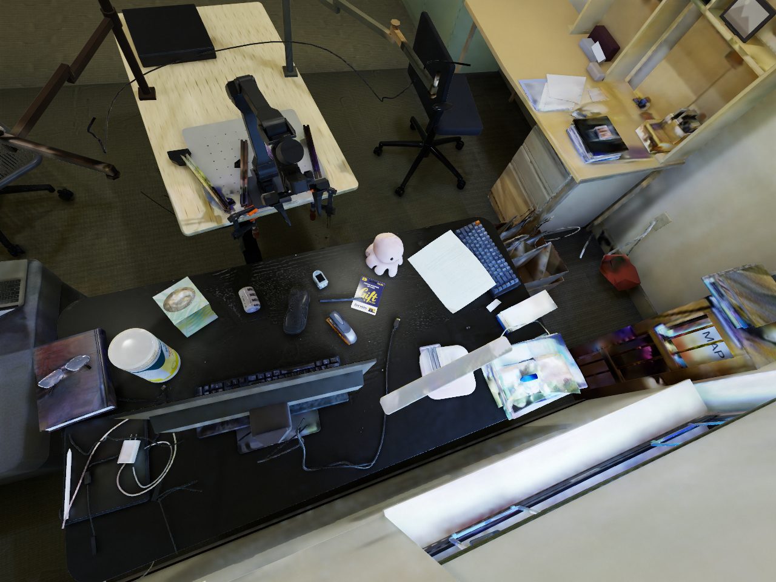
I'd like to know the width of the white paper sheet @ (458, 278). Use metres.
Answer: 0.28 m.
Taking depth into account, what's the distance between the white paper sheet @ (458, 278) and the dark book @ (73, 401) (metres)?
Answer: 1.27 m.
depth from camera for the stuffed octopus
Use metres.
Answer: 1.32 m.
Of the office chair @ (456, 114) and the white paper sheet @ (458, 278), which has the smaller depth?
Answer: The white paper sheet.
